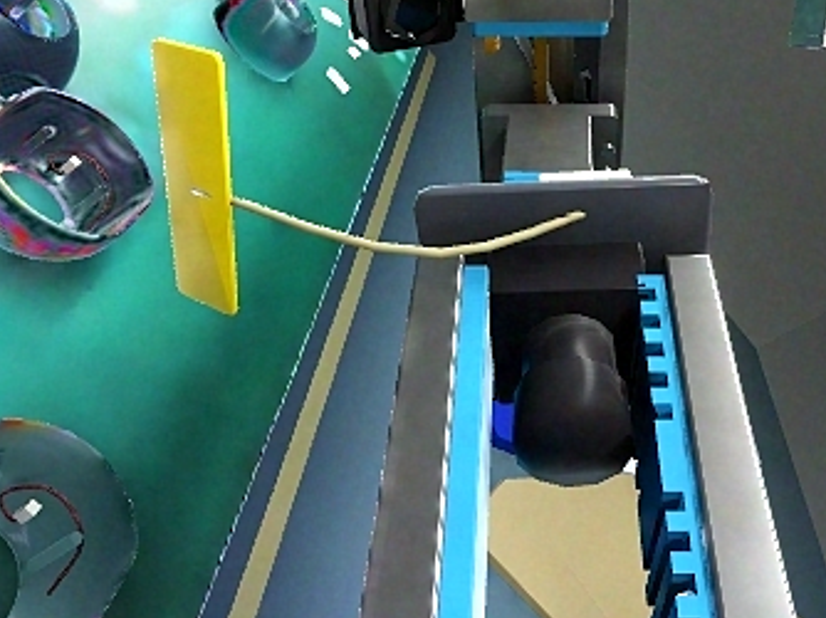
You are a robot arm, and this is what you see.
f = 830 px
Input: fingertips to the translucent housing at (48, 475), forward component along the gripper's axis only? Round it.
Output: ~6 centimeters
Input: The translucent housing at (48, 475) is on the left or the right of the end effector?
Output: left
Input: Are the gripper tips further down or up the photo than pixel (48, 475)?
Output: up
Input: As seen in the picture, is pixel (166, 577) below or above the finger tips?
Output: below
